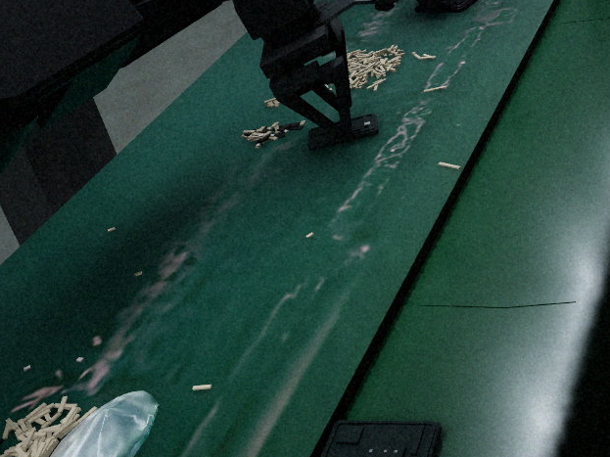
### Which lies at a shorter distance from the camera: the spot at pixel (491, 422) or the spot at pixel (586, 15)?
spot at pixel (491, 422)

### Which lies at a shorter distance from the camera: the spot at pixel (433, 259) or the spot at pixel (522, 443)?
spot at pixel (522, 443)

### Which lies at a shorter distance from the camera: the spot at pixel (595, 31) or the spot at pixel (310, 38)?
spot at pixel (310, 38)

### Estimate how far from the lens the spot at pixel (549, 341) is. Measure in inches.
25.3

